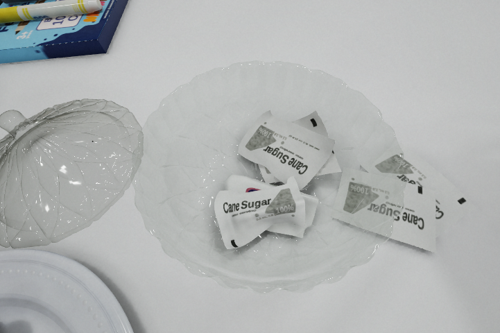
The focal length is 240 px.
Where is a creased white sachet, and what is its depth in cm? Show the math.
Position in the image: (251, 218)
Edge pixels: (217, 222), (303, 198)
Span in the image = √((303 − 217)² + (222 − 198)²) = 89 px
Physical span ≈ 4.9 cm
Depth = focal length × physical span ÷ span in the image = 240 × 4.9 ÷ 89 = 13.2 cm
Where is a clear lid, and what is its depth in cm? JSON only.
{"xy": [59, 199], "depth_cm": 15.6}
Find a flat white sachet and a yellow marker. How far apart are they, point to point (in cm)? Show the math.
Flat white sachet: pixel (269, 136), depth ≈ 16.2 cm
Yellow marker: pixel (41, 11), depth ≈ 27.6 cm
Gap across the image ≈ 28.0 cm
Depth gap = 27.6 − 16.2 = 11.4 cm
Straight-line distance = √(gap across the image² + depth gap²) = √(28.0² + 11.4²) = 30.2 cm
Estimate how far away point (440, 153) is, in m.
0.165
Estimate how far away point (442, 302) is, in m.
0.121
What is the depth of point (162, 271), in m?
0.141
